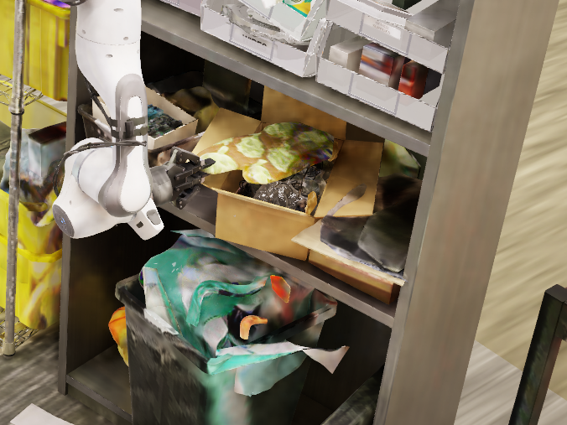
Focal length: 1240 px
Quick sanity check: the point at 373,0 more than 100 centimetres out from the camera? Answer: yes
What is the distance between the camera and the tan cardboard seen at 325,255? Use centimetres. Roughly is fine. Say it as you would aloud. Answer: two hundred thirty-nine centimetres
Looking at this photo, what's the depth of the point at 7,294? Use centimetres. Roughly is fine. Say it as you would aloud. Answer: three hundred fifteen centimetres
Find the distance between the point at 408,366 and the camera. Use centimetres. Roughly is fine. Say it as you would aloud. Answer: two hundred fifty centimetres
What's the depth of the point at 176,54 in this frame? Use centimetres. Roughly is fine. Say it as you would aloud. Answer: two hundred ninety-five centimetres
From this vantage point, how far off is the point at 78,112? Use centimetres. Roughly is fine. Say it as you would aloud. Answer: two hundred seventy-four centimetres
How far from the camera would you say the point at 169,291 is? Use centimetres. Roughly is fine. Say it as you would aloud. Answer: two hundred seventy-one centimetres
